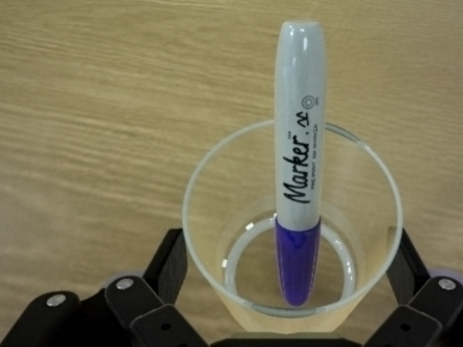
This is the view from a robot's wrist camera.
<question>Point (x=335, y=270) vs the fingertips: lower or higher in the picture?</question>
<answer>Lower</answer>
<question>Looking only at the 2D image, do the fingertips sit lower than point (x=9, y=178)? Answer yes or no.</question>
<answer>Yes</answer>
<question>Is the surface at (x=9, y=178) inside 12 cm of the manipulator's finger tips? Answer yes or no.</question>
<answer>No</answer>
